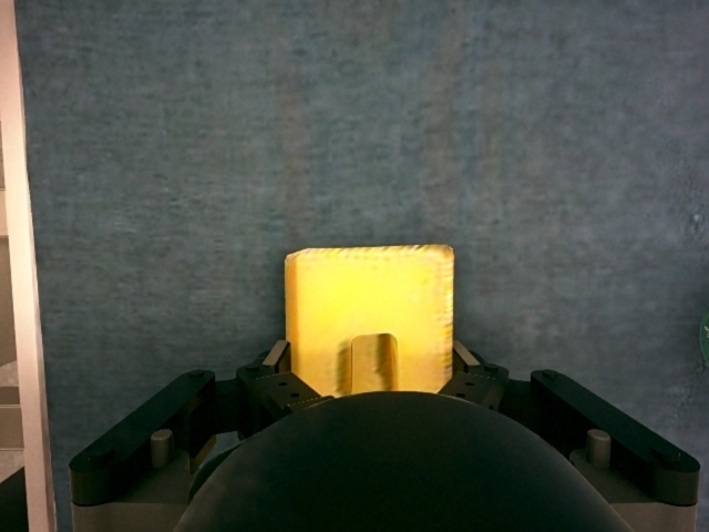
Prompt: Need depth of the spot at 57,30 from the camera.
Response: That's 7.2 inches.

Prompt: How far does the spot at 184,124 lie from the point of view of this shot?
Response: Somewhere near 7.4 inches.

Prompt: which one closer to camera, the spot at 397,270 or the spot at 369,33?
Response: The spot at 397,270, it seems.

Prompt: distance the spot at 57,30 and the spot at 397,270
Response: About 7.7 inches, straight-line.

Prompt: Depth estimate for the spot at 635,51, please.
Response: Close to 7.3 inches.

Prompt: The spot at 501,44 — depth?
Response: Approximately 7.3 inches.

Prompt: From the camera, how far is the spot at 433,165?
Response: Roughly 7.5 inches.

